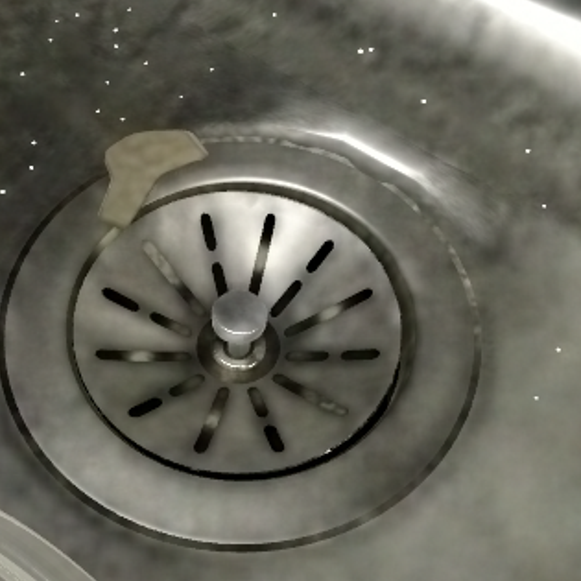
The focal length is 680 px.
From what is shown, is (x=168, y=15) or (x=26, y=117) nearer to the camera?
(x=26, y=117)

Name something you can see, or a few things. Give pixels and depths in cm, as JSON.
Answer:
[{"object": "sink drain strainer", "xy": [227, 377], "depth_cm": 17.8}]

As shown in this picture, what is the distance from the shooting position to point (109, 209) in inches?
7.08

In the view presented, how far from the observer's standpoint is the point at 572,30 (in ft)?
0.645

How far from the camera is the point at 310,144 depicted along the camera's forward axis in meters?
0.199

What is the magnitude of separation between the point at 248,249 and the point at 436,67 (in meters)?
0.076

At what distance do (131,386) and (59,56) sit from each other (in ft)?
0.354

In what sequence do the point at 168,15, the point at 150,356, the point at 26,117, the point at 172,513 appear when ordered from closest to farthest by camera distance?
1. the point at 172,513
2. the point at 150,356
3. the point at 26,117
4. the point at 168,15

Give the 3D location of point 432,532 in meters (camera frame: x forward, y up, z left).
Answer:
(0.139, -0.050, -0.030)

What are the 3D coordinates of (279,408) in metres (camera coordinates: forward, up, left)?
(0.168, -0.030, 0.003)

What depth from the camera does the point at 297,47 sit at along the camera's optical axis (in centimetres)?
21.1

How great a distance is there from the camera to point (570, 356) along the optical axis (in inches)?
6.44

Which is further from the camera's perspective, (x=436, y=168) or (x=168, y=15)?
(x=168, y=15)

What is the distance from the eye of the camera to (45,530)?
0.132 meters

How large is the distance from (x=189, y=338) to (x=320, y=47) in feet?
0.317

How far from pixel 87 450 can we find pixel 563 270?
12.4cm

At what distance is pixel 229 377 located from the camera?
178 mm

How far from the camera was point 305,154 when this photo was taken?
0.198 metres
